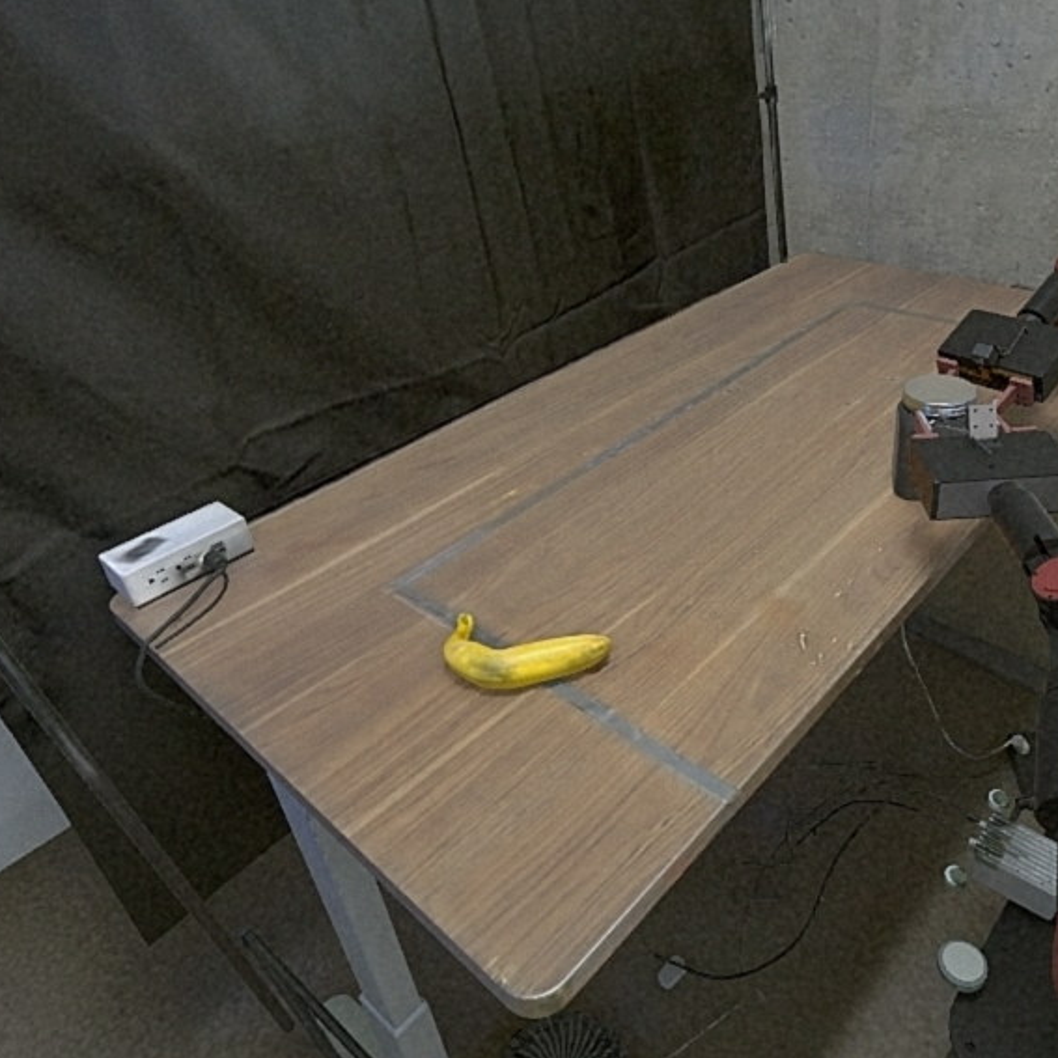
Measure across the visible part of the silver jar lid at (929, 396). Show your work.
Physical size ≈ 8.1 cm
Edge pixels: (901, 396), (975, 396)
Size in the image = 975 − 901 = 74 px
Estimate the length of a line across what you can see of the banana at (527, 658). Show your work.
Physical size ≈ 14.0 cm
Edge pixels: (444, 645), (585, 668)
Size in the image = √((585 − 444)² + (668 − 645)²) = 143 px
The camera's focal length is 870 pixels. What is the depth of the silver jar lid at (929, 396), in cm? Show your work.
Depth = focal length × physical size / size in the image = 870 × 8.1 / 74 = 95.2 cm
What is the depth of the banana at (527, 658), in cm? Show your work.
Depth = focal length × physical size / size in the image = 870 × 14.0 / 143 = 85.2 cm
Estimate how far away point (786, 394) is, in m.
1.32
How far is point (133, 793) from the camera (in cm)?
108.3
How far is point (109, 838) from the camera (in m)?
1.07
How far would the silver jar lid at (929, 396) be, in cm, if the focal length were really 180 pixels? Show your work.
Depth = focal length × physical size / size in the image = 180 × 8.1 / 74 = 19.7 cm
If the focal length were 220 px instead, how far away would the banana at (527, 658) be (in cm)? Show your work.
Depth = focal length × physical size / size in the image = 220 × 14.0 / 143 = 21.5 cm
